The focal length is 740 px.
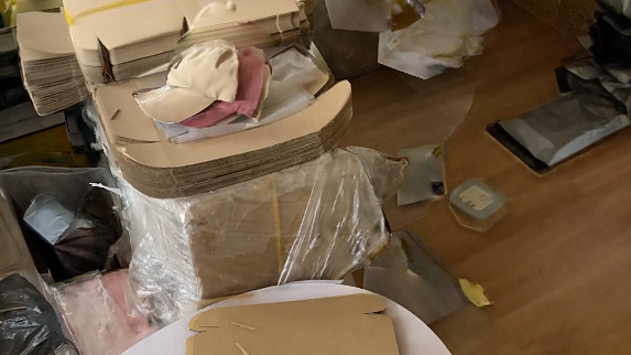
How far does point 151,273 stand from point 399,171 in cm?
56.3

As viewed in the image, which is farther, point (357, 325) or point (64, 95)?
point (64, 95)

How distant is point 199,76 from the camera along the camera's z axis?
145.8 centimetres

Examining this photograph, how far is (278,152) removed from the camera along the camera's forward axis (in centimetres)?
142.8

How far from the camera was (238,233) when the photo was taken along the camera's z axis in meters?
1.450

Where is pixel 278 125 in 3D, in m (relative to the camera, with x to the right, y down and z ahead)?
(-0.074, -0.103, 1.462)

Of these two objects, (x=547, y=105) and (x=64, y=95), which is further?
(x=547, y=105)

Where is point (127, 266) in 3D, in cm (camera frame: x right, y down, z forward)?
(-46.4, 21.8, 183.1)

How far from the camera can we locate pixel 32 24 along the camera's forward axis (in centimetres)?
180.3

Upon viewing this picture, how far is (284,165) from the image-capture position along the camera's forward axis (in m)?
1.447

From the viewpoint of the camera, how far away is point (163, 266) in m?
1.541

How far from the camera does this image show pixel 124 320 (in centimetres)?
163.6

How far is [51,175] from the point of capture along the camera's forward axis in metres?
1.921

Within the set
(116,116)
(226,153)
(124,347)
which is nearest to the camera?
(226,153)

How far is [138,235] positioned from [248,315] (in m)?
0.340

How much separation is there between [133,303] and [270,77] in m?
0.582

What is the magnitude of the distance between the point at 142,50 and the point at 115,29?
0.083 meters

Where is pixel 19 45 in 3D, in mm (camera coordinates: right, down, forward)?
(-696, -309, 1739)

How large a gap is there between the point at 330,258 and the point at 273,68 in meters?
0.420

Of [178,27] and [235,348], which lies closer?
[235,348]

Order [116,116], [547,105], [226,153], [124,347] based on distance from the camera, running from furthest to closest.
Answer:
[547,105] → [124,347] → [116,116] → [226,153]

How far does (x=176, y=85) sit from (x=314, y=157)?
1.026ft

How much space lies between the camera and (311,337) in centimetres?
143.2
